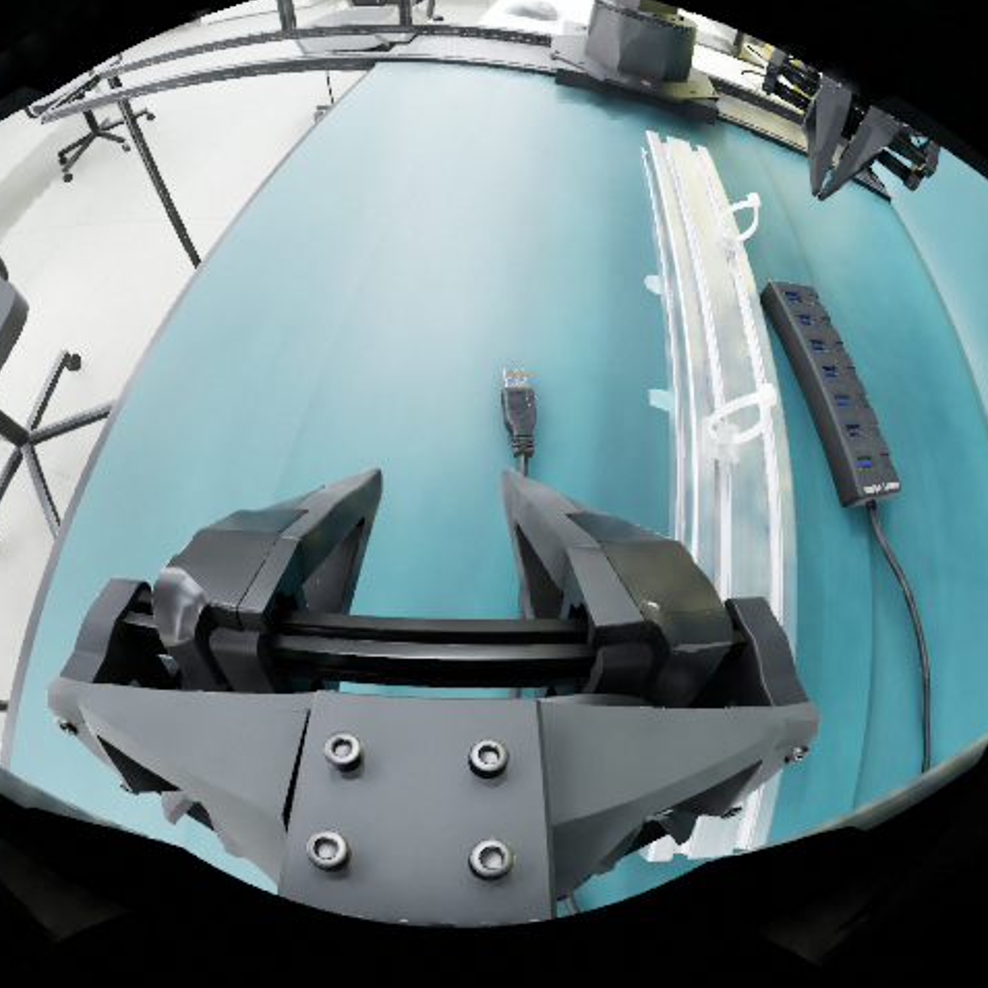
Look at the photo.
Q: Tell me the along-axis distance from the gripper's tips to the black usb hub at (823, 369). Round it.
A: around 11 centimetres
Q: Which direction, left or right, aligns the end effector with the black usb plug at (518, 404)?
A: right
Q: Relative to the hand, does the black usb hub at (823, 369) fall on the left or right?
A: right
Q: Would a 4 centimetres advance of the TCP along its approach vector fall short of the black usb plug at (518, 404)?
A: yes
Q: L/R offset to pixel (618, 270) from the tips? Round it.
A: right: 11 centimetres
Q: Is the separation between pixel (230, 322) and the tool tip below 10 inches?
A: yes
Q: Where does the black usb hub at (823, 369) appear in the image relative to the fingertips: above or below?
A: above
